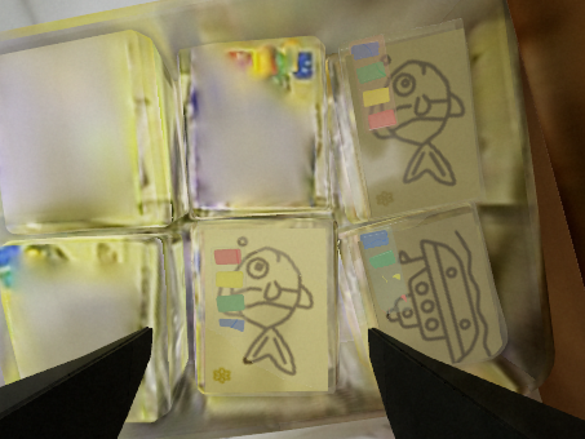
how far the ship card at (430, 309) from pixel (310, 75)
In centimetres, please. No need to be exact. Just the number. 19
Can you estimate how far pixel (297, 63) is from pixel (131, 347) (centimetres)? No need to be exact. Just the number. 19
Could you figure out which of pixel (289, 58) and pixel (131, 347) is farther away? pixel (289, 58)
